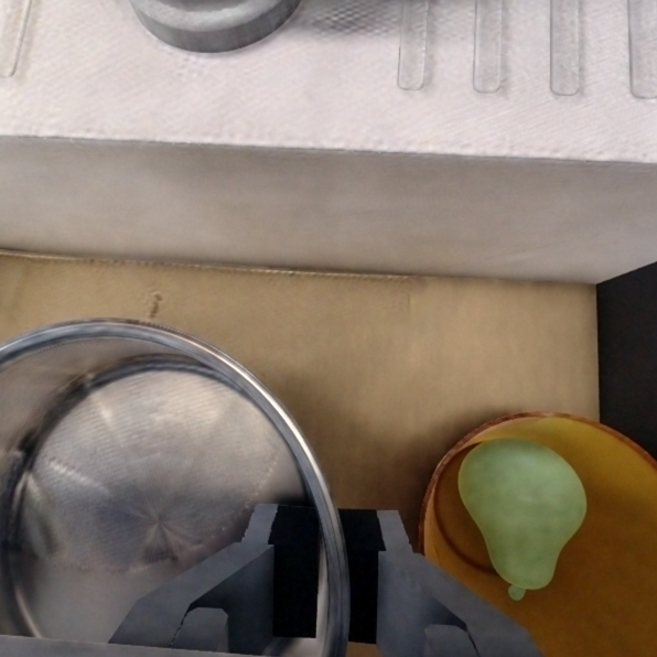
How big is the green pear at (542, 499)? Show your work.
Physical span ≈ 3.8 cm
Edge pixels: (480, 531), (580, 481)
Span in the image = √((580 - 480)² + (531 - 481)²) = 112 px
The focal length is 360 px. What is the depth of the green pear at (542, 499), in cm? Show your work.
Depth = focal length · physical span / span in the image = 360 · 3.8 / 112 = 12.2 cm
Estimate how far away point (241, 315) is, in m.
0.18
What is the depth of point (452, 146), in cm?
8.8
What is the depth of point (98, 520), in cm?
9.6
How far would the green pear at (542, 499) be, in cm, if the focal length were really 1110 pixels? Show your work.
Depth = focal length · physical span / span in the image = 1110 · 3.8 / 112 = 37.7 cm
